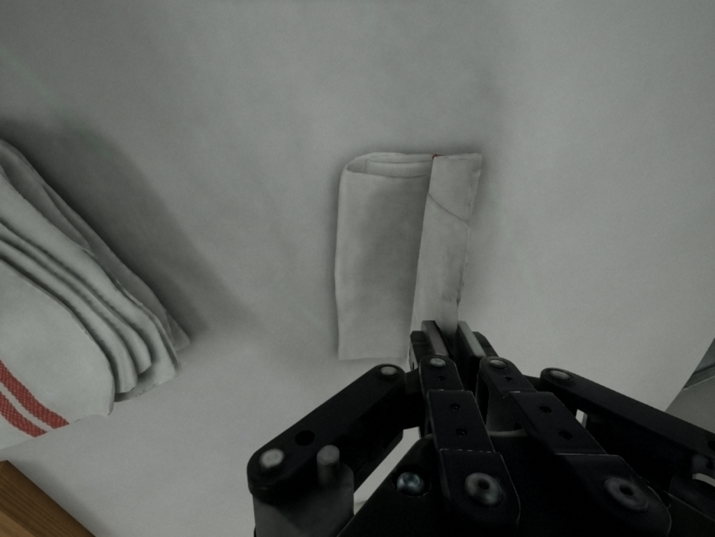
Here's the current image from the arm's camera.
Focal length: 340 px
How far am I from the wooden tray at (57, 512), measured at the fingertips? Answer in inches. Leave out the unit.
13.5
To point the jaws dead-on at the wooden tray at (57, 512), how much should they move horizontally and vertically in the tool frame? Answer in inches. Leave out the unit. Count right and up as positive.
[-11.2, -7.3]
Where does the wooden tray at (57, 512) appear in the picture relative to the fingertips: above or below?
below
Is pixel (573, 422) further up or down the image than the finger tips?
down
